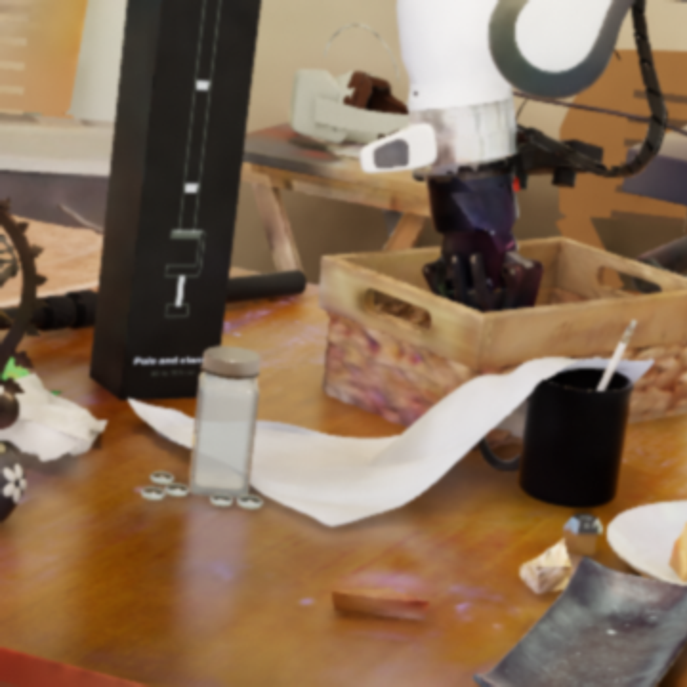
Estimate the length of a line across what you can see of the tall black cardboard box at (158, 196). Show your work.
True size ≈ 10.6 cm
Opposite edges: (107, 191), (236, 204)
Size in pixels = √((236 - 107)² + (204 - 191)²) = 130 px
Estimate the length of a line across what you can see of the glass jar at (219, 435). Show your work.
True size ≈ 4.4 cm
Opposite edges: (192, 433), (253, 439)
Size in pixels = √((253 - 192)² + (439 - 433)²) = 61 px
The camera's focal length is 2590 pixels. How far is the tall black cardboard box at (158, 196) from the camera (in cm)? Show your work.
Distance = focal length · true size / size in pixels = 2590 · 10.6 / 130 = 211.2 cm
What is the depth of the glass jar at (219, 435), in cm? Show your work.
Distance = focal length · true size / size in pixels = 2590 · 4.4 / 61 = 186.8 cm
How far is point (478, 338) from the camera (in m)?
2.07
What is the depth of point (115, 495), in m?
1.89
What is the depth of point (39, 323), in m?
2.25
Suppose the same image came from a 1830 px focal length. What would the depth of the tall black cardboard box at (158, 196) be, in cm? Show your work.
Distance = focal length · true size / size in pixels = 1830 · 10.6 / 130 = 149.2 cm
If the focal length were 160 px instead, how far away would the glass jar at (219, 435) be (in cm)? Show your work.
Distance = focal length · true size / size in pixels = 160 · 4.4 / 61 = 11.5 cm
